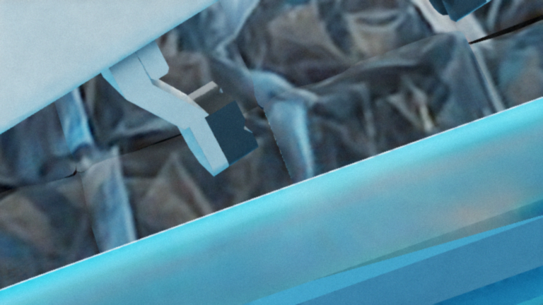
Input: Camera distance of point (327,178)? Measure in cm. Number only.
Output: 28.7
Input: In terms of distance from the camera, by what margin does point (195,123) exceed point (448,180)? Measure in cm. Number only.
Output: 16.9
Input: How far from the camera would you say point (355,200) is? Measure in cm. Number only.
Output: 28.4
